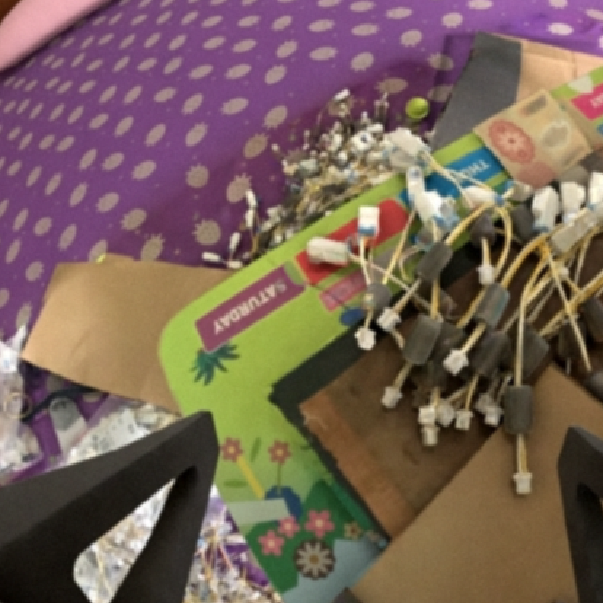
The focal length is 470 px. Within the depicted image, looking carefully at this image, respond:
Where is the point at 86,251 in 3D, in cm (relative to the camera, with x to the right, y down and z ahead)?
(-34.3, -7.5, 69.4)

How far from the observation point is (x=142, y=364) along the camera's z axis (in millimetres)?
577

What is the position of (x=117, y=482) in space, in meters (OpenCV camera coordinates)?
(-0.034, 0.032, 0.076)

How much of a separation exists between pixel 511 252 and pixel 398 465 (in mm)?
116

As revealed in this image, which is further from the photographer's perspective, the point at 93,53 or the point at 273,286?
the point at 93,53

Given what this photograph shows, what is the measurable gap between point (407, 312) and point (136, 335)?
47.4 cm

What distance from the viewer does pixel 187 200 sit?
66.8 centimetres

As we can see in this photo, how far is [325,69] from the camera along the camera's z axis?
694 millimetres

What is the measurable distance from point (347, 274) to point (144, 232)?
0.487m

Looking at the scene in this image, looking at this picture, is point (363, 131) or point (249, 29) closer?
point (363, 131)

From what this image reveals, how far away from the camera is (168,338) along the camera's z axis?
0.288m

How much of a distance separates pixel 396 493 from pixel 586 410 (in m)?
0.091

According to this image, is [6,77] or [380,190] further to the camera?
[6,77]

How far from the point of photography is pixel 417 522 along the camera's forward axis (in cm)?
18.1

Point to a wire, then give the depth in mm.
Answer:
[520, 417], 168 mm

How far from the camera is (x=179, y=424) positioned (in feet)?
0.342

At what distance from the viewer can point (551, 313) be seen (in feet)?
0.656

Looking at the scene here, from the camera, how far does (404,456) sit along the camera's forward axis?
198 mm
